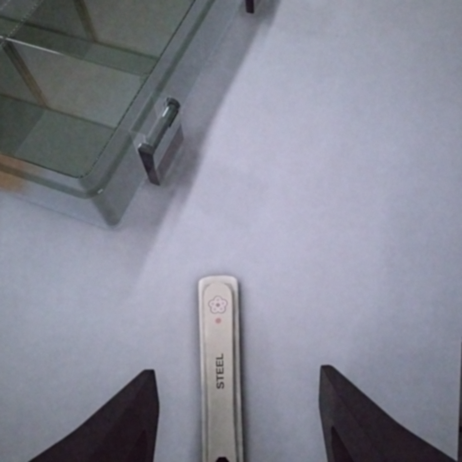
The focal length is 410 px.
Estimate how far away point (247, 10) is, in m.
0.220
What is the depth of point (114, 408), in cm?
8.3
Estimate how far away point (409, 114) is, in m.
0.194
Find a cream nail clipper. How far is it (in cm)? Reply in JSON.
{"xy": [218, 348], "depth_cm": 13.9}
